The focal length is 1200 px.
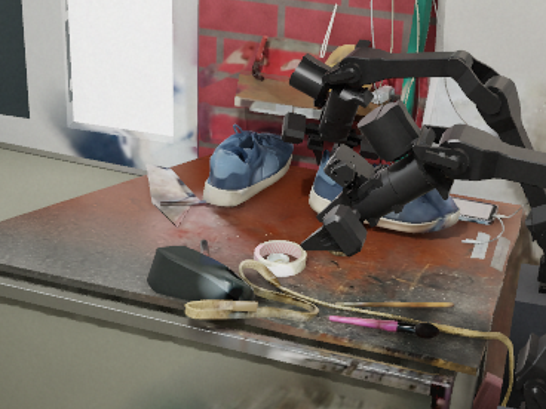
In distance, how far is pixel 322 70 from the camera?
2.145 metres

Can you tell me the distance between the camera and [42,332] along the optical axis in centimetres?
217.6

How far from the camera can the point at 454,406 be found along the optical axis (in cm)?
212.6

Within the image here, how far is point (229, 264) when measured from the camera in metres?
2.161

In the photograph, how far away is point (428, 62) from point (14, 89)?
1074mm

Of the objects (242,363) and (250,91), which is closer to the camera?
(242,363)

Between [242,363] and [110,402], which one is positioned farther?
[110,402]

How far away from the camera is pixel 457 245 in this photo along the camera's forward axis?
2.263m

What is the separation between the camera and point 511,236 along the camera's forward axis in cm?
230.6

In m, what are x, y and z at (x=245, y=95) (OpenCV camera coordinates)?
(-0.055, -0.218, 2.402)

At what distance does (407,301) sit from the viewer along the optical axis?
2071 mm

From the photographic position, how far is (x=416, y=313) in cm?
203.9

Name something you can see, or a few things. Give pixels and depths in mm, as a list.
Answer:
- long beige cord (192, 310): 2007 mm
- white tape roll (288, 270): 2127 mm
- smartphone (485, 212): 2364 mm
- blue sneaker (238, 169): 2324 mm

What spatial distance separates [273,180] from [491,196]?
0.449m

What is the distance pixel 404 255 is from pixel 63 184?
0.737 meters

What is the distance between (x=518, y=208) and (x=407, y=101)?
0.313 metres

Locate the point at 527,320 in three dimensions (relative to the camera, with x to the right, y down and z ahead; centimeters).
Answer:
(45.0, 20.6, 210.4)

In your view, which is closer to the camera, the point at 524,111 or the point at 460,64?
the point at 460,64
